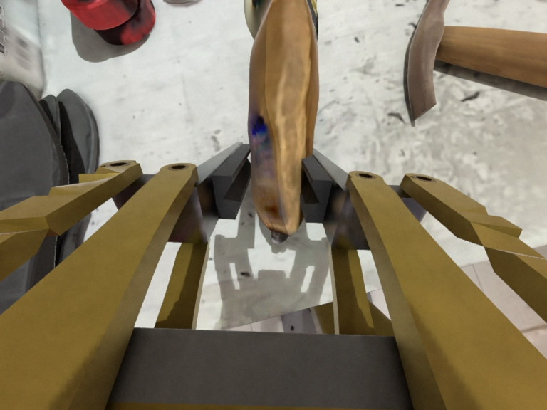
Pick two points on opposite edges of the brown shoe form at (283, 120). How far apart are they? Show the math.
True size ≈ 4.1 cm
Opposite edges: (247, 122), (315, 120)
Apparent size = √((315 - 247)² + (122 - 120)²) = 68 px
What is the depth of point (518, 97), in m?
0.155
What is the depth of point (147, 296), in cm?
15.9
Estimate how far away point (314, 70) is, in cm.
8.6
